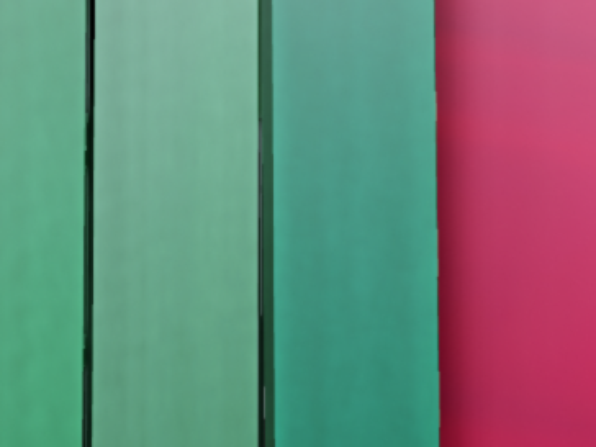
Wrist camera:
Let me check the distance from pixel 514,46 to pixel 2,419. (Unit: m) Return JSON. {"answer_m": 0.065}
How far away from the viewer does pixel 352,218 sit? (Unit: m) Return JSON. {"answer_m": 0.129}
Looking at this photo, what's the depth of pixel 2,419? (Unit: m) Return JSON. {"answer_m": 0.129}
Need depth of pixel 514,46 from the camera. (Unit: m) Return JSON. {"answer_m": 0.143}
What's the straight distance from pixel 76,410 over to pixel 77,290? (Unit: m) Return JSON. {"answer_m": 0.011}
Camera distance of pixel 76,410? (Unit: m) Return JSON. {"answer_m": 0.129}
